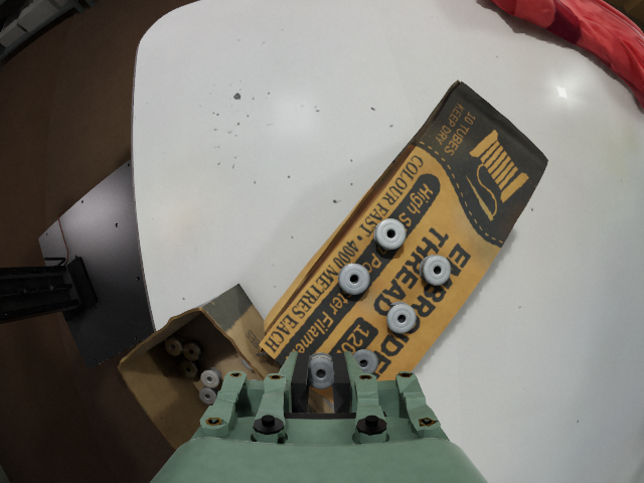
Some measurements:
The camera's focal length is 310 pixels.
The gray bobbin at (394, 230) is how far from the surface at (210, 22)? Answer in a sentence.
The estimated distance from the gray bobbin at (394, 230) to the surface at (210, 22) is 381 mm.
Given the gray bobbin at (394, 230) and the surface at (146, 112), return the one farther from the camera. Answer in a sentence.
Between the gray bobbin at (394, 230) and the surface at (146, 112), the greater distance from the camera belongs to the surface at (146, 112).
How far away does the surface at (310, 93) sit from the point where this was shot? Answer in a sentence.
Measured from the camera, the surface at (310, 93) is 328 mm away.
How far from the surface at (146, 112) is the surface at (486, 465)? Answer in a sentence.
Taking depth into account, the surface at (486, 465) and the surface at (146, 112) are 667 mm apart.
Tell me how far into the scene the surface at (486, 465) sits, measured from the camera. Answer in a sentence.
Looking through the camera, the surface at (486, 465) is about 311 mm away.
